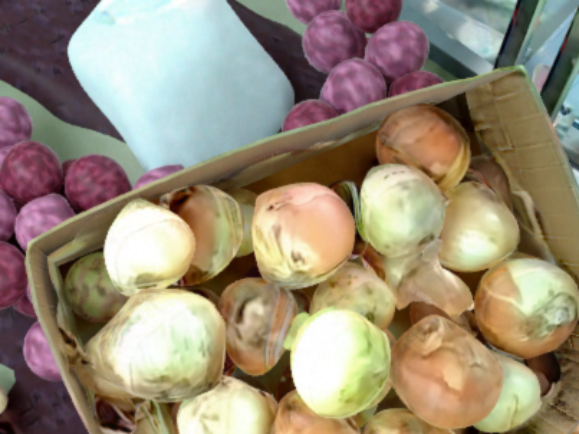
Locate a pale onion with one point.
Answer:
[334,374]

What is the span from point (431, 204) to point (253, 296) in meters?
0.18

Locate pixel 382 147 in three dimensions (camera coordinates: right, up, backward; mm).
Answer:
(91, 68, -1067)

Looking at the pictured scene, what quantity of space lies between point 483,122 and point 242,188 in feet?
0.89

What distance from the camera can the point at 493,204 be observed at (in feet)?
3.51

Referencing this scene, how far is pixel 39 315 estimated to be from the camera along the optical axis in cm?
92.4

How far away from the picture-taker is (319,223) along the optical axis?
0.97 m

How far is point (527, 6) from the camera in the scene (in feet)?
3.95

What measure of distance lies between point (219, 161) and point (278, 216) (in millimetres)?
71

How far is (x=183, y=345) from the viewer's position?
0.90 meters

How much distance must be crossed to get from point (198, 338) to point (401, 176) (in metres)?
0.24

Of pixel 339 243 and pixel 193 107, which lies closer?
pixel 339 243

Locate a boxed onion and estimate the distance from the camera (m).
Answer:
(394, 207), 0.989 m

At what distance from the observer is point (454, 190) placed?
108.0cm

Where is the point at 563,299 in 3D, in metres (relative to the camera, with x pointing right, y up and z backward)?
(0.264, -0.080, -1.059)

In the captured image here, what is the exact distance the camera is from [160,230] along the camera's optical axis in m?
0.93

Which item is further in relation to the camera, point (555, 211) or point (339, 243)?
point (555, 211)

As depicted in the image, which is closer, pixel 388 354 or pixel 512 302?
pixel 388 354

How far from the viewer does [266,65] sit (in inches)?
54.03
